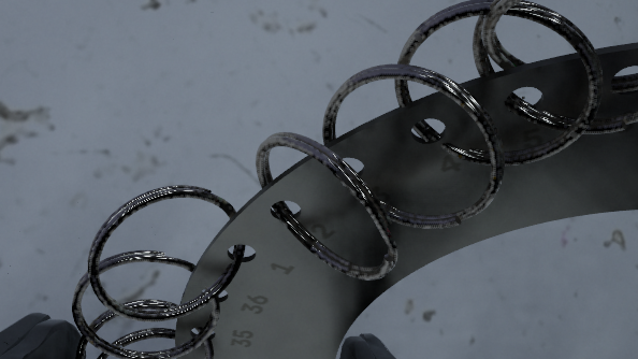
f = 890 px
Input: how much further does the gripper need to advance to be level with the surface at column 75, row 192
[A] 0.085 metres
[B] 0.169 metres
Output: [A] 0.085 metres
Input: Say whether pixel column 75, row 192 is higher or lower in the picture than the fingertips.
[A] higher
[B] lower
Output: [A] higher
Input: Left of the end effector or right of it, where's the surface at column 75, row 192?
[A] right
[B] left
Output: [B] left
